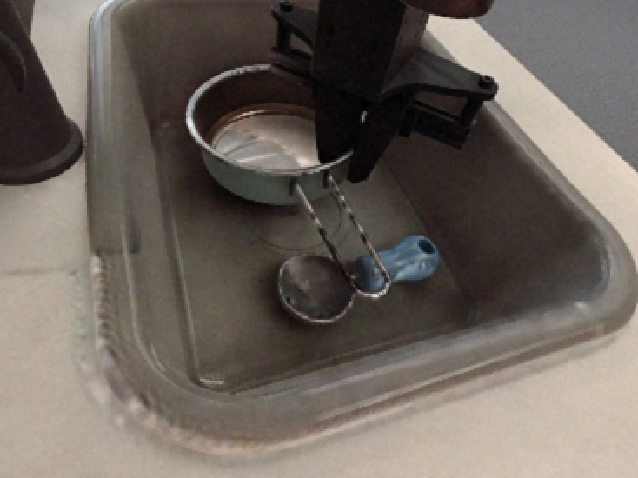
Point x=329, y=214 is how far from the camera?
227 mm
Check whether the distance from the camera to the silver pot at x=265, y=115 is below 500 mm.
Yes
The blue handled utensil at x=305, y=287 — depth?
189 mm
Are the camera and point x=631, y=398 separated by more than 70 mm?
Yes
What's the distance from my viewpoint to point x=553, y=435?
101 mm
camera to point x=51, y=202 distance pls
126 mm
